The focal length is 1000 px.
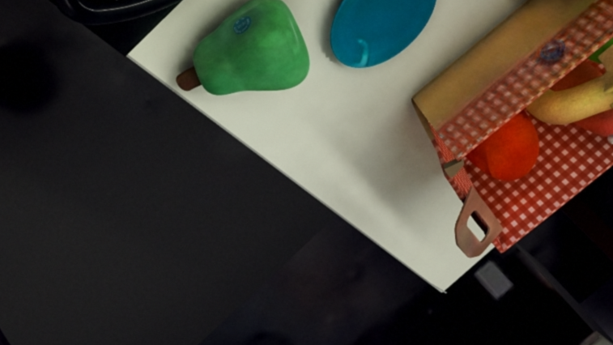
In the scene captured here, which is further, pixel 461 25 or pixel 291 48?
pixel 461 25

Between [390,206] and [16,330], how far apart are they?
1268 mm

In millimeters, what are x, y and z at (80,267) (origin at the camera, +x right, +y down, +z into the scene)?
(-462, 194, 2010)

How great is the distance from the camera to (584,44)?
82.8cm

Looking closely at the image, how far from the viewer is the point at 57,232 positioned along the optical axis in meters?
1.91

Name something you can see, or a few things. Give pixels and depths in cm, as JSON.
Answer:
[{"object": "green toy pear", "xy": [257, 40], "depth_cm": 68.7}, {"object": "toy banana", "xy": [561, 110], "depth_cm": 87.5}, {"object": "blue disc", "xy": [367, 30], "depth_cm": 81.1}]

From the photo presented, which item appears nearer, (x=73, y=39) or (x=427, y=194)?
(x=427, y=194)

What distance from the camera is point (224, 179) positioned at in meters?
2.06

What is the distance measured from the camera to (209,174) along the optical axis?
2030 mm

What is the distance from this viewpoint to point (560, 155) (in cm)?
98.0

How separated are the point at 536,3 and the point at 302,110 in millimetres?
229

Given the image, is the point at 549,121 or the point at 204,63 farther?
the point at 549,121

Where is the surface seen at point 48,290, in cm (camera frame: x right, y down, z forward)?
(-52.9, 24.1, 200.4)

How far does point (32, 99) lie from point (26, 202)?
23.6 centimetres

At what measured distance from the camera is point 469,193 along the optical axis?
2.847ft

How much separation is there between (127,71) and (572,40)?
3.443 ft

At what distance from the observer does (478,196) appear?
0.88 metres

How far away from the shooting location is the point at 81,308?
209.8 cm
